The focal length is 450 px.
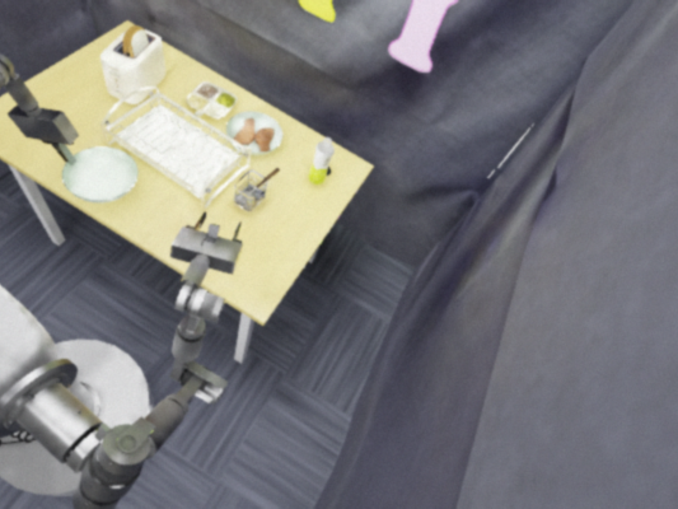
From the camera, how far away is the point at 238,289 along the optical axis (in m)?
1.380

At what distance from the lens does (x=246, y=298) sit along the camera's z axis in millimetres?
1372

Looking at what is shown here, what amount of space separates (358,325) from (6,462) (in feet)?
4.791

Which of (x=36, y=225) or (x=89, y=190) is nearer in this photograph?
(x=89, y=190)

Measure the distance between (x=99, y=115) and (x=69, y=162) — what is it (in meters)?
0.317

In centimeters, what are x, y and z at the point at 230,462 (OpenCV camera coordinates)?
(-43.9, 84.1, 180.6)

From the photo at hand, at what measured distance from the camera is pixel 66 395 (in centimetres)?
85.7

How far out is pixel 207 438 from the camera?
71.95 inches

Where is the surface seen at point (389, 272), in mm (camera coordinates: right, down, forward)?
(273, 100, 2443)

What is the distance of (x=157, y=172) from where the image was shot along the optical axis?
1.515 meters

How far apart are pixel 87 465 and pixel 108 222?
79.8 cm

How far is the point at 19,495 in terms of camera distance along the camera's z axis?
5.197 feet

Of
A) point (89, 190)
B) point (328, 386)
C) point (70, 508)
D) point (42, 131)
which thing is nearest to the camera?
point (42, 131)

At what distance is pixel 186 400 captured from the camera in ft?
3.694

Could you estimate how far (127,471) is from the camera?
0.791 m

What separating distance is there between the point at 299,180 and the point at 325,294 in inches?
31.33

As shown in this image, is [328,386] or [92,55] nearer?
[92,55]
